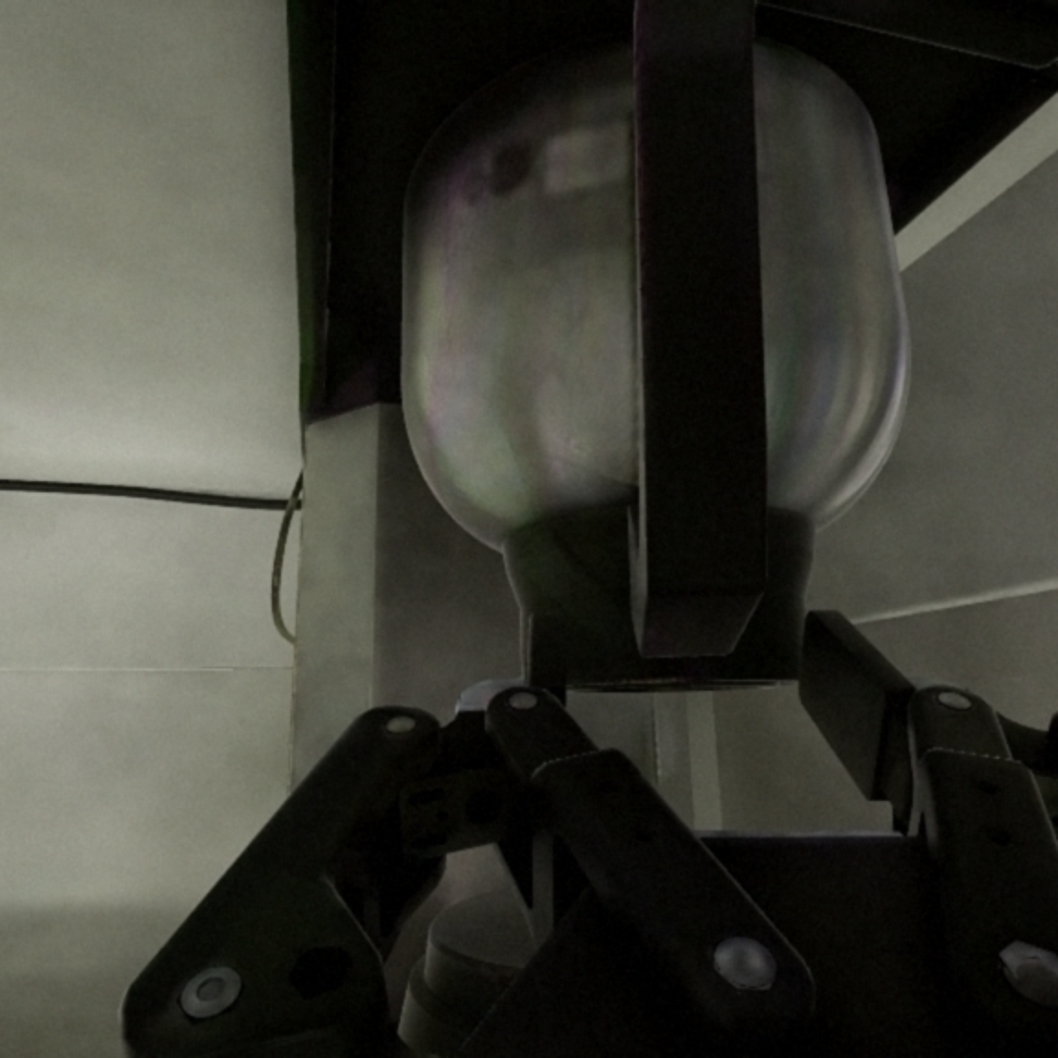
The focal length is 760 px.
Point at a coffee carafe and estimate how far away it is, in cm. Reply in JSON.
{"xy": [676, 239], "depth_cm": 14.1}
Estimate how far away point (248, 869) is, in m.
0.085
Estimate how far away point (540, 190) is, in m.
0.197
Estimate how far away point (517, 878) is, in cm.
11.4
